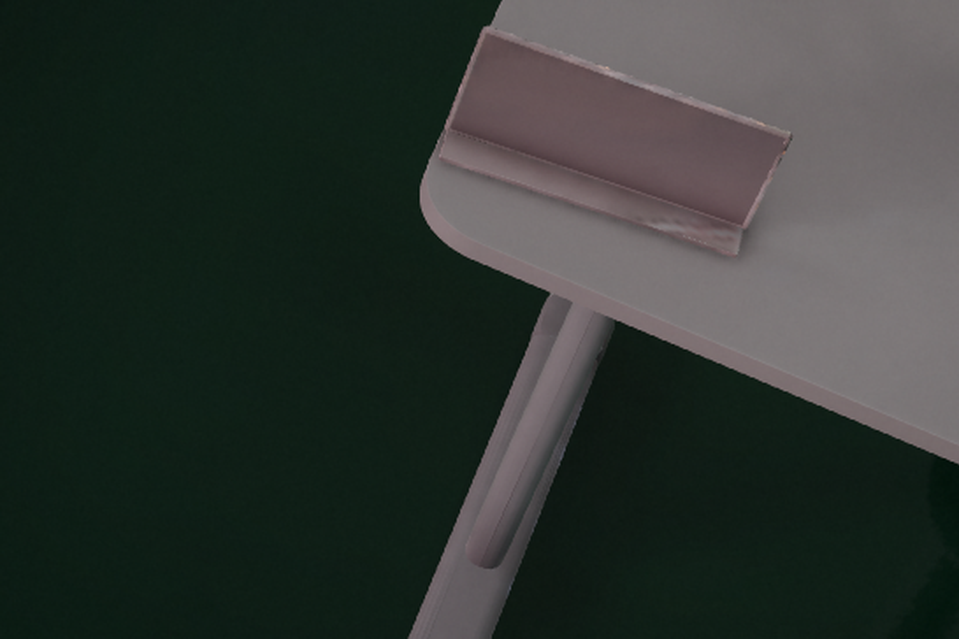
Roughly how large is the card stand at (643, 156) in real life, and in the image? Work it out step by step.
Actual size: about 20.5 cm
Opposite edges: (458, 90), (762, 198)
Size in pixels = sqrt((762 - 458)^2 + (198 - 90)^2) = 323 px
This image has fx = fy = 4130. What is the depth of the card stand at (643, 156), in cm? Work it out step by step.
Distance from the camera = focal length * actual size / size in pixels = 4130 * 20.5 / 323 = 262.1 cm
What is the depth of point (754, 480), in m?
3.439
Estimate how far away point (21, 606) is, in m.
3.153
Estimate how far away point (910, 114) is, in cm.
277.3
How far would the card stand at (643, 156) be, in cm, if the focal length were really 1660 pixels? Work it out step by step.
Distance from the camera = focal length * actual size / size in pixels = 1660 * 20.5 / 323 = 105.4 cm
